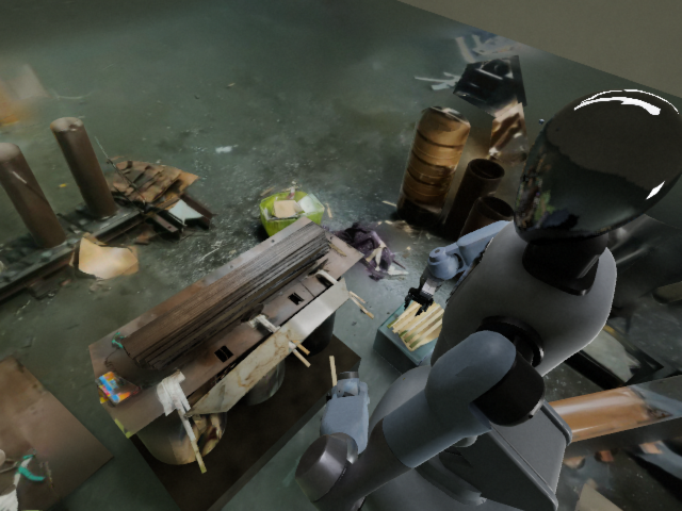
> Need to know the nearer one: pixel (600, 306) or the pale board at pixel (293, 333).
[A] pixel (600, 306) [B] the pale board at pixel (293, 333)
A
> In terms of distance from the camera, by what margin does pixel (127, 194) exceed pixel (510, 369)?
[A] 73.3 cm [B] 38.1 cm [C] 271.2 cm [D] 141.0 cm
D
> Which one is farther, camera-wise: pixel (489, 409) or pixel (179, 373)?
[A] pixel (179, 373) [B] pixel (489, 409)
A
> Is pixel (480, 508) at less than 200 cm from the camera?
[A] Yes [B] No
A
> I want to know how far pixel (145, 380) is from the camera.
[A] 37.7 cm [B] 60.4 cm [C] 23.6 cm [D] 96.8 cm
D
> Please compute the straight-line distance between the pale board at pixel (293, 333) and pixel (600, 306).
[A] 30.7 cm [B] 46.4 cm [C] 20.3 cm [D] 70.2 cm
D
